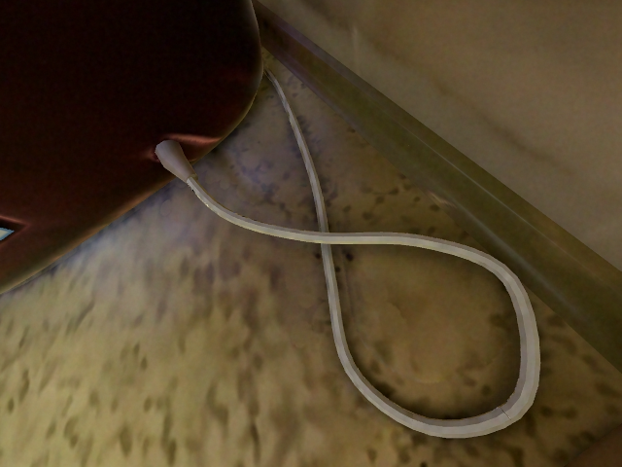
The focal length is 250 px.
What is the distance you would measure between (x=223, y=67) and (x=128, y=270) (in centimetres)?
15.3

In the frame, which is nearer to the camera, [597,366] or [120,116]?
[597,366]

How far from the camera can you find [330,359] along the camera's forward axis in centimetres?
12.8

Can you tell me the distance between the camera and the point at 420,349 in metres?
0.120

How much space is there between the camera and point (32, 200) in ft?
0.463

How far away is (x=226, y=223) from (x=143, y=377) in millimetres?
105

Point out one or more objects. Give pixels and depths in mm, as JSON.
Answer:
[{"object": "white cord", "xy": [491, 423], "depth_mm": 95}]

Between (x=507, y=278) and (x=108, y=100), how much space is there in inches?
7.98

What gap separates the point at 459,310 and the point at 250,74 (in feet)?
0.625

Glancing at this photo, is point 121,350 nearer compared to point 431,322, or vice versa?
point 431,322

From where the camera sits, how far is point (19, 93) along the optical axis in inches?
4.18

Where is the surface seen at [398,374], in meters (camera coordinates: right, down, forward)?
(0.042, 0.066, 0.118)

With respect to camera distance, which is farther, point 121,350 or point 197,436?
point 121,350

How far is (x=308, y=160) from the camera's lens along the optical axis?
17.0 centimetres

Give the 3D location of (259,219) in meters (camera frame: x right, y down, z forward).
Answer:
(-0.035, -0.010, 0.170)

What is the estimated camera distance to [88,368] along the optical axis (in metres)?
0.161

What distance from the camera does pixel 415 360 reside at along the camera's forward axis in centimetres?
11.9

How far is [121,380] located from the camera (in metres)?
0.152
